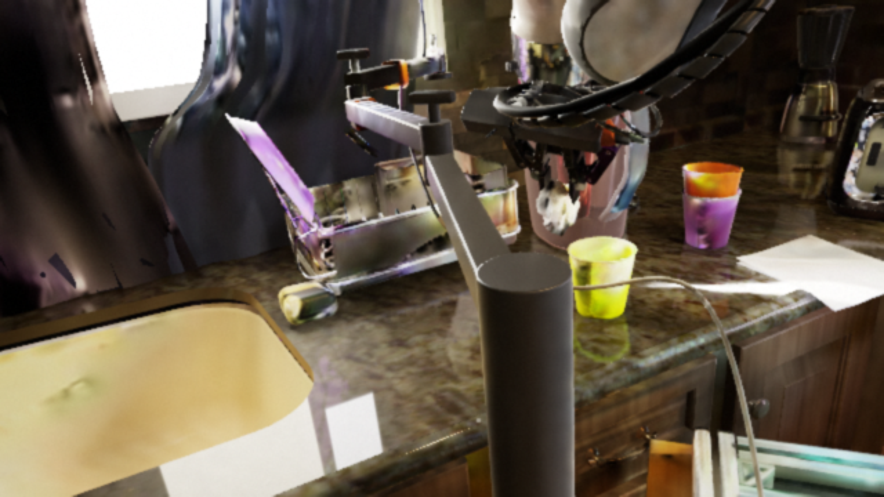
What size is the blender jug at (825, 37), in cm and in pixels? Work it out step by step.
Real size ≈ 13.1 cm
Opposite edges: (825, 5), (825, 68)
Size in pixels = 68 - 5 = 63 px
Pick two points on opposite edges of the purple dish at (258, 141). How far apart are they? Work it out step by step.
Real size ≈ 14.9 cm
Opposite edges: (240, 118), (313, 216)
Size in pixels = √((313 - 240)² + (216 - 118)²) = 122 px
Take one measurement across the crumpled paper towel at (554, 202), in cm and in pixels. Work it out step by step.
Real size ≈ 5.5 cm
Opposite edges: (542, 190), (574, 222)
Size in pixels = √((574 - 542)² + (222 - 190)²) = 45 px
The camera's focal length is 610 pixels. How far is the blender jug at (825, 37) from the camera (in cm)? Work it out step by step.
Depth = focal length · real size / size in pixels = 610 · 13.1 / 63 = 126.8 cm
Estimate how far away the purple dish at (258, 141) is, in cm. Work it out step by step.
Depth = focal length · real size / size in pixels = 610 · 14.9 / 122 = 74.5 cm
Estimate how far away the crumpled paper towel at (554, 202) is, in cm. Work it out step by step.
Depth = focal length · real size / size in pixels = 610 · 5.5 / 45 = 74.6 cm
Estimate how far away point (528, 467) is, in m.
0.214
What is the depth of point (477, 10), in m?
1.131
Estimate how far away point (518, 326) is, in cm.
19.2
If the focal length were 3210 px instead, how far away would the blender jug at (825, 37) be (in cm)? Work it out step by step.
Depth = focal length · real size / size in pixels = 3210 · 13.1 / 63 = 667.5 cm
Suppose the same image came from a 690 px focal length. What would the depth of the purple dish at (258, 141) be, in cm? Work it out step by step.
Depth = focal length · real size / size in pixels = 690 · 14.9 / 122 = 84.3 cm
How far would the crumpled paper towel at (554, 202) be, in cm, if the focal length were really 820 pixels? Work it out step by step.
Depth = focal length · real size / size in pixels = 820 · 5.5 / 45 = 100.2 cm
